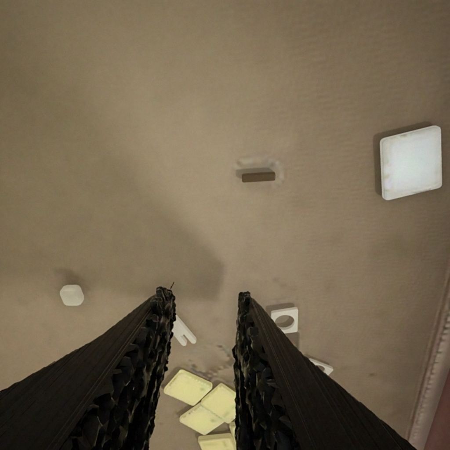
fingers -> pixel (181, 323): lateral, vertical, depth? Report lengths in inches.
left 0.4in / down 0.5in / forward 0.3in
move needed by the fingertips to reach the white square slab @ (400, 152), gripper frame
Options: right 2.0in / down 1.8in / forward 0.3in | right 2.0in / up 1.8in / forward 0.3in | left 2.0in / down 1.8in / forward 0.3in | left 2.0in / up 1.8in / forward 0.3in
right 2.0in / up 1.8in / forward 0.3in
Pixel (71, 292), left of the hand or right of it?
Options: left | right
left
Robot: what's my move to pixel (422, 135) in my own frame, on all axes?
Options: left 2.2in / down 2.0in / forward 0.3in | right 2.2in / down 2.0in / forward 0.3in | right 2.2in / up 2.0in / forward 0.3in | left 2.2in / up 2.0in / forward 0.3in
right 2.2in / up 2.0in / forward 0.3in
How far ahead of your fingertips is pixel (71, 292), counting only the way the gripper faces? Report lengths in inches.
0.2in
